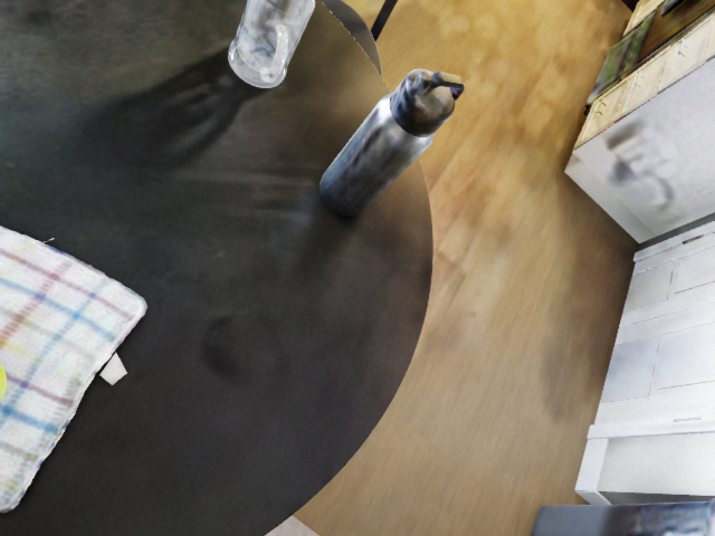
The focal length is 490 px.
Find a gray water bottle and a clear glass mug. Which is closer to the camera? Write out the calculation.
Gray water bottle: at (369, 149), depth ≈ 64.1 cm
Clear glass mug: at (261, 46), depth ≈ 71.8 cm
Depths: 64.1 < 71.8
Closer to the camera: gray water bottle
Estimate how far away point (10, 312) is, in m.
0.527
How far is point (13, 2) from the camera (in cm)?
65.6
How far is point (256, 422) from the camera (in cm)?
60.8
